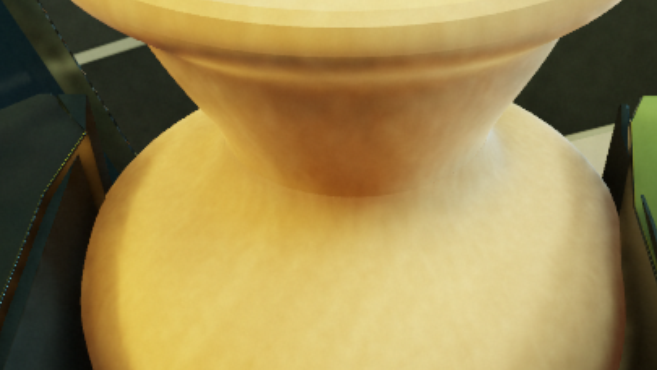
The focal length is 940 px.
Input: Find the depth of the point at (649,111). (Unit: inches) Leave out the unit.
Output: 3.1
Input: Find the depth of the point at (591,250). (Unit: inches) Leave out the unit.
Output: 2.8
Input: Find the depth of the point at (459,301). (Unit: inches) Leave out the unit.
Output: 2.6
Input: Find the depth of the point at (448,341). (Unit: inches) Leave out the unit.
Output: 2.5
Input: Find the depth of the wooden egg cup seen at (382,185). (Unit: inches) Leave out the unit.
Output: 2.6
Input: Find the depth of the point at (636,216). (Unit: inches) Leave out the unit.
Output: 2.7
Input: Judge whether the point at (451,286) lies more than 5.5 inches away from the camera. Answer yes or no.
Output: No.
